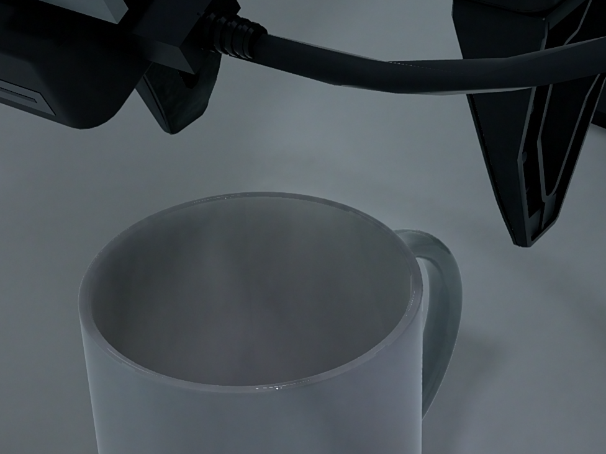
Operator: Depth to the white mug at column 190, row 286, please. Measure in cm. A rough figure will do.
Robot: Approx. 51 centimetres
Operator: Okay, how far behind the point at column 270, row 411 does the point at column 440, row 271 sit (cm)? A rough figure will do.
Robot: Approx. 9 centimetres
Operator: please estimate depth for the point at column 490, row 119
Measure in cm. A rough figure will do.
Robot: Approx. 40 centimetres
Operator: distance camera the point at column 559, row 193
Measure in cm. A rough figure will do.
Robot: Approx. 45 centimetres
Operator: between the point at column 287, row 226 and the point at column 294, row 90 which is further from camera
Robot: The point at column 294, row 90
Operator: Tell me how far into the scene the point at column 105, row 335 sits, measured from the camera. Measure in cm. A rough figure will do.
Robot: Approx. 48 centimetres
